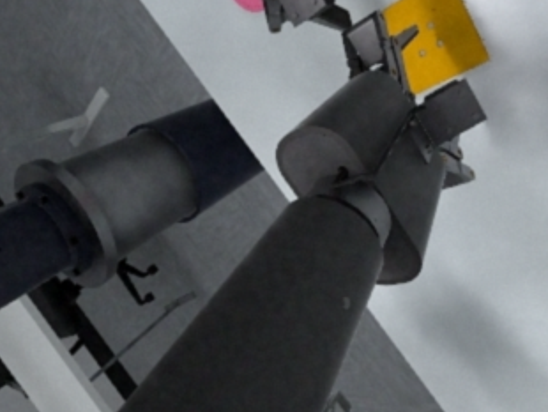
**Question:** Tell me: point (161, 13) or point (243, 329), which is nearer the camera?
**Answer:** point (243, 329)

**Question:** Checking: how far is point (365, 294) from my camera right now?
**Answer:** 13.9 centimetres

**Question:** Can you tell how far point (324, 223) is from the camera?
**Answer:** 14.0 centimetres

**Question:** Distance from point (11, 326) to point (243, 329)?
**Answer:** 196.8 centimetres

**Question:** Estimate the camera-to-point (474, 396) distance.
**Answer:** 53.4 centimetres

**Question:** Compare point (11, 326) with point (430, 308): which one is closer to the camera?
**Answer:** point (430, 308)

